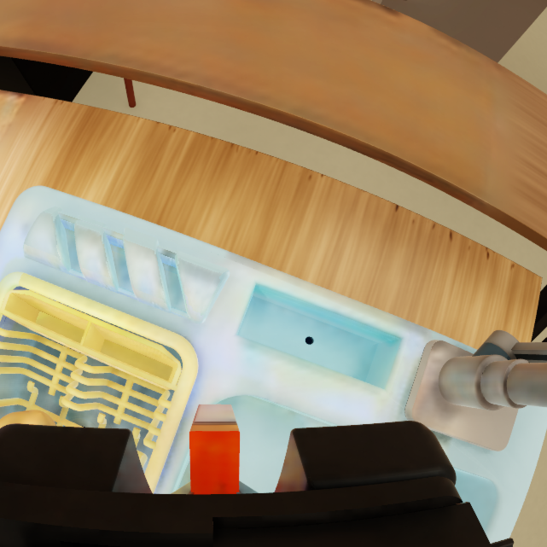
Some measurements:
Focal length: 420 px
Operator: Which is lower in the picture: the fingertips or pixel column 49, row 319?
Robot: the fingertips
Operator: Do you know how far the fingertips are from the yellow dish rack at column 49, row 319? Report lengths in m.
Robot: 0.166 meters
